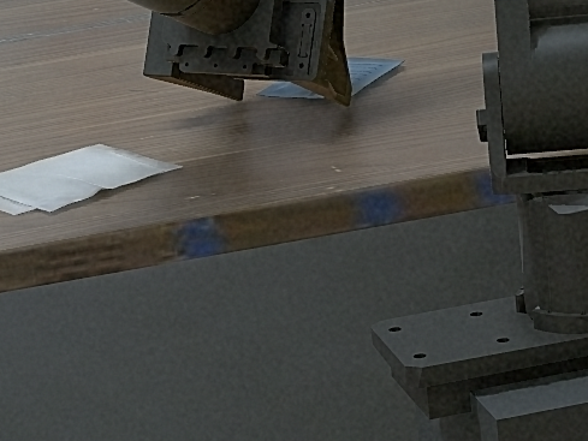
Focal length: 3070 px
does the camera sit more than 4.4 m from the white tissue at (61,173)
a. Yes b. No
b. No
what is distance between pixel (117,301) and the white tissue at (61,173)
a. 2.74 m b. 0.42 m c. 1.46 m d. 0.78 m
c. 1.46 m
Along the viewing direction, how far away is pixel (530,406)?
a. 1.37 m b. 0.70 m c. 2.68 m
a. 1.37 m
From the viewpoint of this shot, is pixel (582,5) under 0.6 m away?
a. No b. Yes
a. No
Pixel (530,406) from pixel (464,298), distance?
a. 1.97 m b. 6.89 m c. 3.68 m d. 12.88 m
a. 1.97 m
